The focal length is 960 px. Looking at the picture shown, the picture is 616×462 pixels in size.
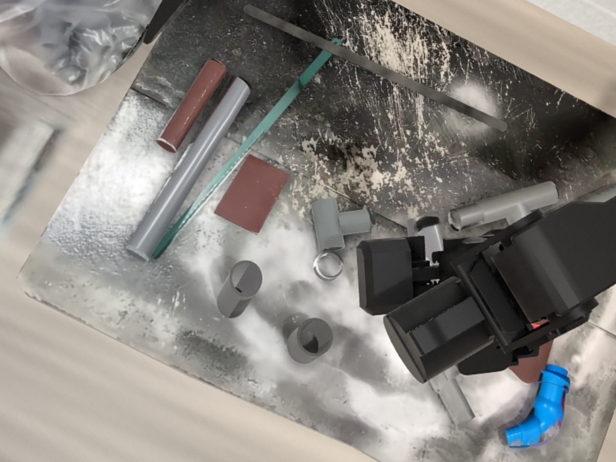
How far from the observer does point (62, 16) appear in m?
1.116

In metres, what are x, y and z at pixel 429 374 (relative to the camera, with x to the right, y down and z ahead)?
(0.087, 0.103, 0.691)

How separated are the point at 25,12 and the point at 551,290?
747 mm

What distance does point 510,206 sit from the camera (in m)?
0.963

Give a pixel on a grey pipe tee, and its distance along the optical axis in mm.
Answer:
(508, 202), 963 mm

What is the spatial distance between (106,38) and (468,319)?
0.640m

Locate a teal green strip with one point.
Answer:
(202, 200)

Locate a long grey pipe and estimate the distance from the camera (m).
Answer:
[144, 230], 0.898 m

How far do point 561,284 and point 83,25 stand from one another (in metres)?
0.707

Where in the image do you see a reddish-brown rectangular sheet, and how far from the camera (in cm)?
(258, 187), 94.8 cm

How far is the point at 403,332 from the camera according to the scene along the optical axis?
0.687 meters

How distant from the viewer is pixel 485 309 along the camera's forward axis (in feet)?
2.233

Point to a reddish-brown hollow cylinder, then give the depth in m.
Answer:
(170, 132), 0.927 m

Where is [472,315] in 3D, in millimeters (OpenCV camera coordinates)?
(116, 60, 680)

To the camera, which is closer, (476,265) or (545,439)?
(476,265)

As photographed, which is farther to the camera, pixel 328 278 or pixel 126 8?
pixel 126 8

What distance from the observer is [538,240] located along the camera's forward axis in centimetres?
63.3

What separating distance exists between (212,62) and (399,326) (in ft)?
1.260

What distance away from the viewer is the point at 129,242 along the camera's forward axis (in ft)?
2.946

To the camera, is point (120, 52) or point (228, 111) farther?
point (120, 52)

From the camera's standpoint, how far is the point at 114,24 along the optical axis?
113.5 centimetres

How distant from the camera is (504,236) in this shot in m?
0.653
